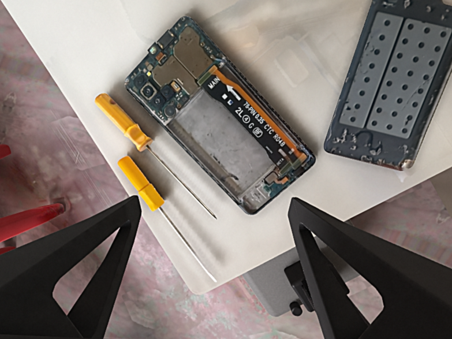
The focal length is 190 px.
In the pointing direction, the distance still to close between the jaws and the yellow handled screwdriver @ column 141, row 138 is 51 mm.
For the fingertips to be even with the open phone @ column 218, row 104, the arm must advance 69 mm.
Using the gripper's own axes, the move from the fingertips to the dark grey phone back cover @ column 428, row 34 is 156 mm to the right, 92 mm up and 86 mm forward.
